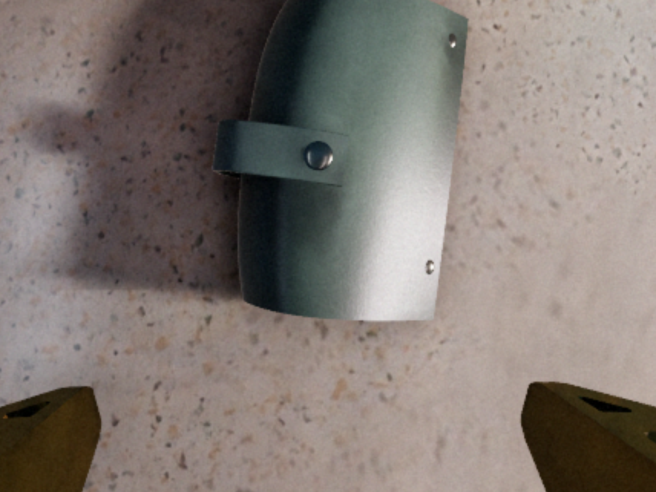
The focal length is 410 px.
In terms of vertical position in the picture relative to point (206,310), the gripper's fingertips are further down.
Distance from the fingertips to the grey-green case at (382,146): 75 mm.
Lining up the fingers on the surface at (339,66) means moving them 10 mm right and 66 mm up.
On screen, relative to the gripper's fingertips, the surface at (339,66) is higher.
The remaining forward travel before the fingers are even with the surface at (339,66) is 59 mm.
